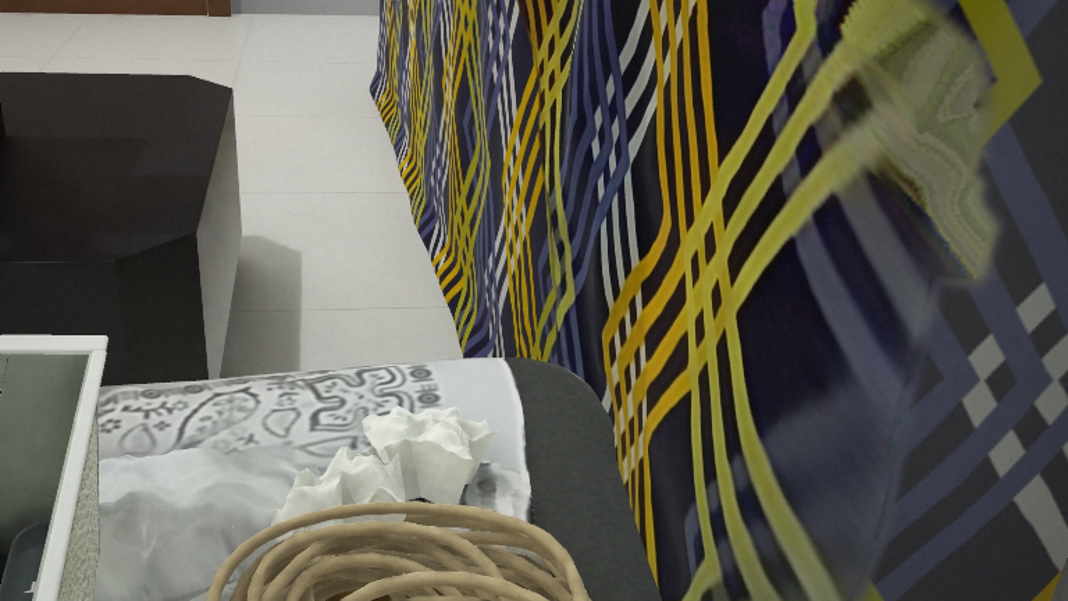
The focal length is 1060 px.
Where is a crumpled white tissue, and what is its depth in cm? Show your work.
Pixel: (441, 457)
Endpoints: (427, 499), (429, 409)
Apparent span = sqrt((429 - 427)^2 + (499 - 409)^2) = 90 px
Physical span: about 3.5 cm
Distance = focal length * physical span / apparent span = 1060 * 3.5 / 90 = 41.2 cm
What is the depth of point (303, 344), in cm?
129.7
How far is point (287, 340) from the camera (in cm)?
130.3
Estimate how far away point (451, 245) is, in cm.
145.6
